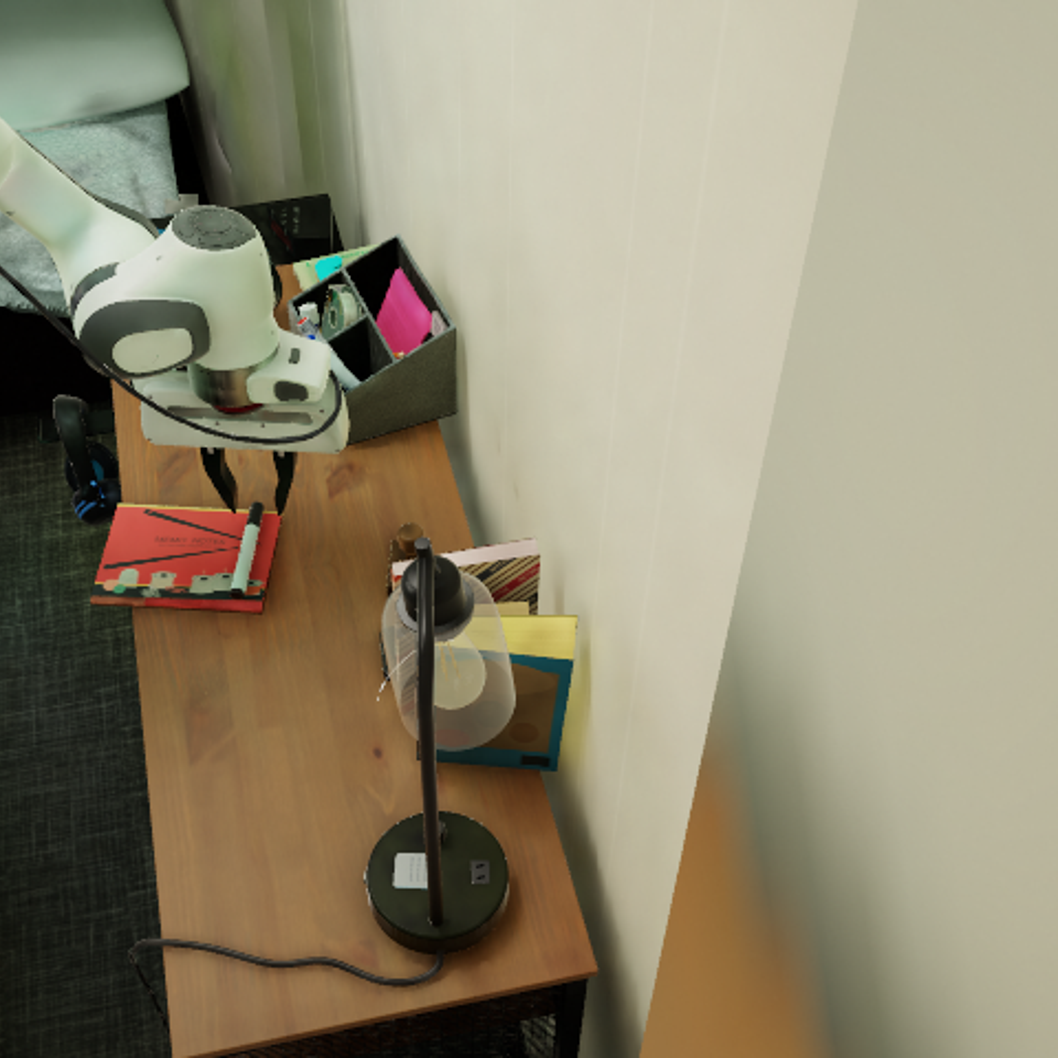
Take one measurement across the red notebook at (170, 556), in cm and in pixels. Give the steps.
Physical span ≈ 18.0 cm
Opposite edges: (103, 553), (273, 563)
Span in the image = √((273 - 103)² + (563 - 553)²) = 170 px
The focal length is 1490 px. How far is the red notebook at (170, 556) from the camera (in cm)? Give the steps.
Distance = focal length × physical span / span in the image = 1490 × 18.0 / 170 = 157.8 cm
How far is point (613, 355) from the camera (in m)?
1.006
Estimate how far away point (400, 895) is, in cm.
127.9
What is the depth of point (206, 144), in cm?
288.5
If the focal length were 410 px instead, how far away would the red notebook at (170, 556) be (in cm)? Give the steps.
Distance = focal length × physical span / span in the image = 410 × 18.0 / 170 = 43.4 cm
